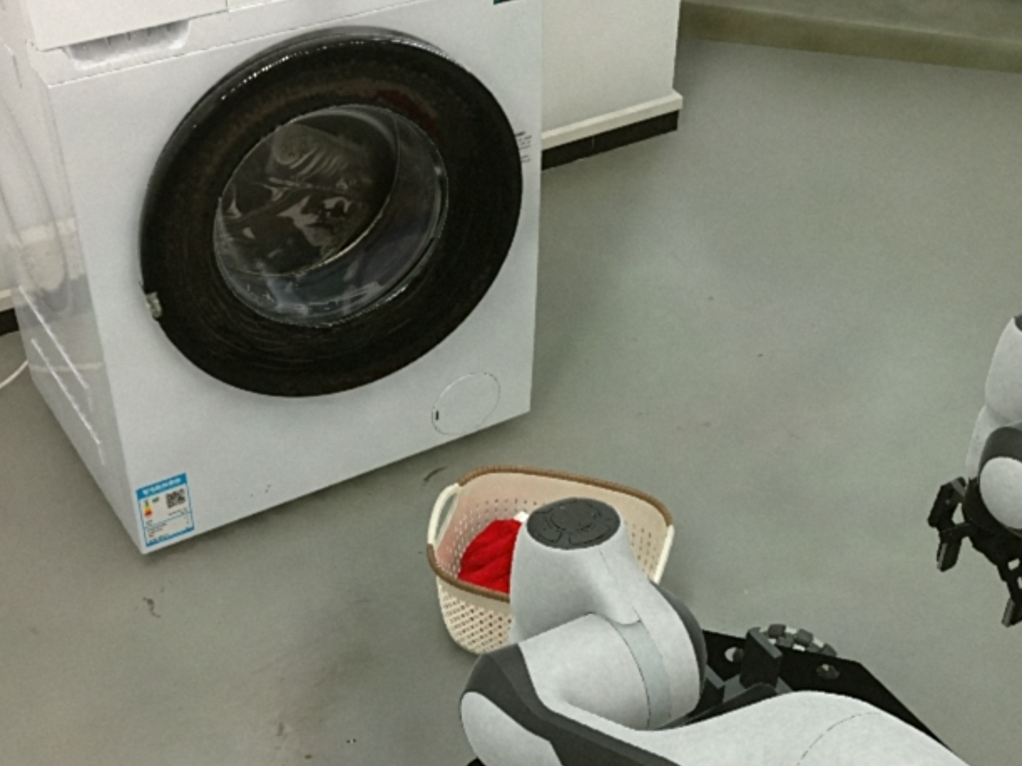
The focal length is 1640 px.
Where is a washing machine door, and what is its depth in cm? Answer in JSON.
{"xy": [305, 208], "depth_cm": 195.6}
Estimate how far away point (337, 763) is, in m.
1.972
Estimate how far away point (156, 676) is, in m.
2.048
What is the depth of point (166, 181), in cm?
178.6
